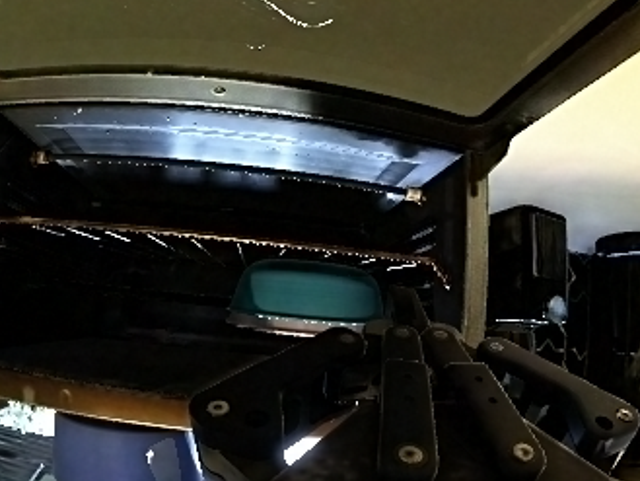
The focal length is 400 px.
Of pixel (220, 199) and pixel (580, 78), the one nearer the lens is pixel (580, 78).
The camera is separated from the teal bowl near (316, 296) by 237 mm.
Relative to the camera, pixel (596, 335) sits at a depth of 599 mm.
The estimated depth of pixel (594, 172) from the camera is 384 mm.
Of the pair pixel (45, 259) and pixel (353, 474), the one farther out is pixel (45, 259).
